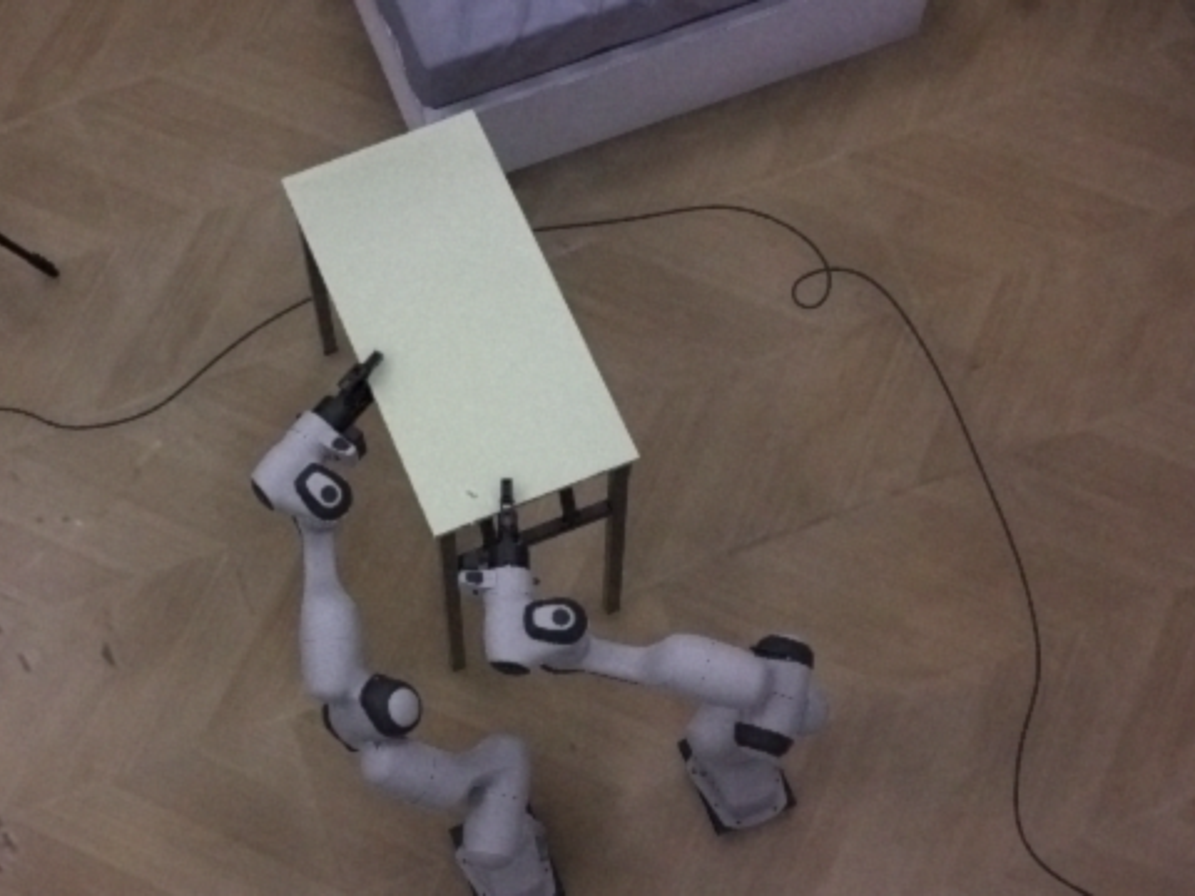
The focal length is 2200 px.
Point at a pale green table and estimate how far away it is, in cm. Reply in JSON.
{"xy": [449, 372], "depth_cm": 401.6}
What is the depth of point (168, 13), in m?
5.271
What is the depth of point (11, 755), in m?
4.557
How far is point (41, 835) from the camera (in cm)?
448.7
